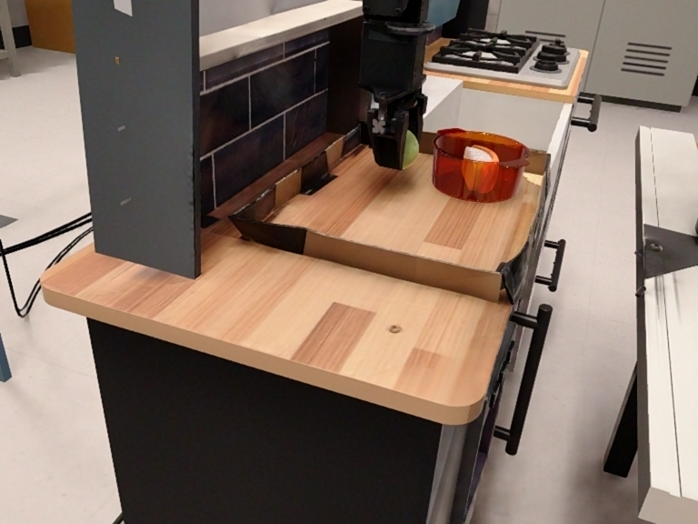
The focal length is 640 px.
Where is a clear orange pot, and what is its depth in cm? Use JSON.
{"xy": [513, 156], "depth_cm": 59.0}
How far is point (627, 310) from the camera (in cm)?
141.9
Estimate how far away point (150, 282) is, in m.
0.414
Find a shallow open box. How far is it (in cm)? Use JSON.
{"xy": [257, 210], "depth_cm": 48.5}
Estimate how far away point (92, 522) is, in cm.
87.0
